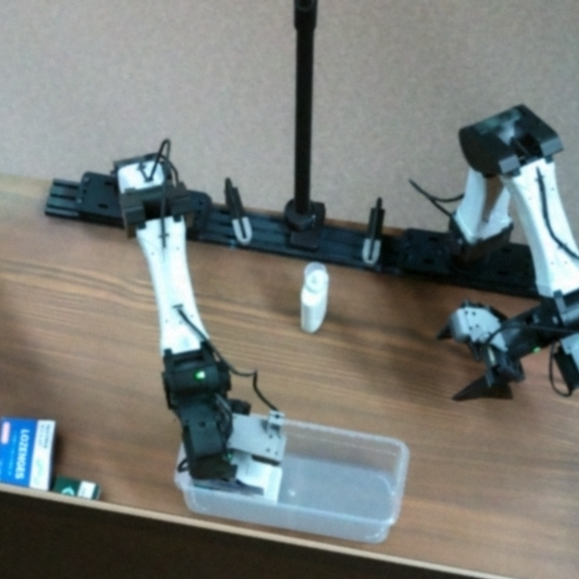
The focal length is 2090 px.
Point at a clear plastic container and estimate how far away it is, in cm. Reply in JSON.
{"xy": [364, 486], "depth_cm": 300.5}
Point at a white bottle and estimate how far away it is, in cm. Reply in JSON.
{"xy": [309, 317], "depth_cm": 307.7}
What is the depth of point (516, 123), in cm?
275.6
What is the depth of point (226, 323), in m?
3.14
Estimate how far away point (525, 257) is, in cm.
312.6
